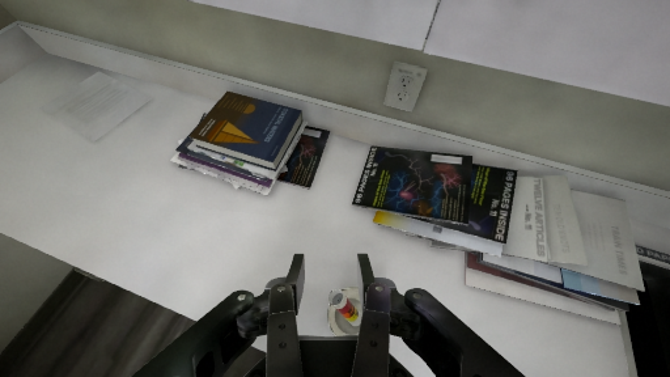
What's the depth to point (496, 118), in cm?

approximately 54.5 centimeters

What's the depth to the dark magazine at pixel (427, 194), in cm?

approximately 59.5 centimeters

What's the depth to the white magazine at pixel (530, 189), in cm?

approximately 56.0 centimeters

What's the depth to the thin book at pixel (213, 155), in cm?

approximately 65.5 centimeters

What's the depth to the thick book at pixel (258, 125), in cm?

approximately 65.9 centimeters

